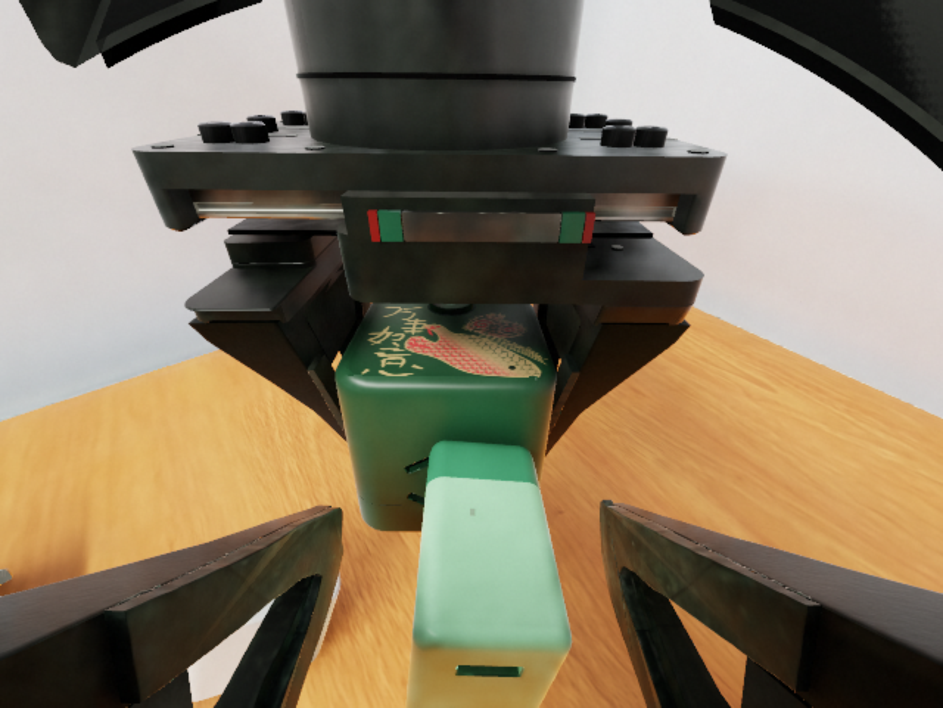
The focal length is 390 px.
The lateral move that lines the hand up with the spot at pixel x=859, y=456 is 25 cm to the right.
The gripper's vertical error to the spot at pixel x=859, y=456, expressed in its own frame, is 5 cm down.
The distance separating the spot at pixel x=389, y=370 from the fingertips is 4 cm.
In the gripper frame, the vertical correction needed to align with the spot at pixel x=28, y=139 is 16 cm up.
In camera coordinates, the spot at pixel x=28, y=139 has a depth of 28 cm.
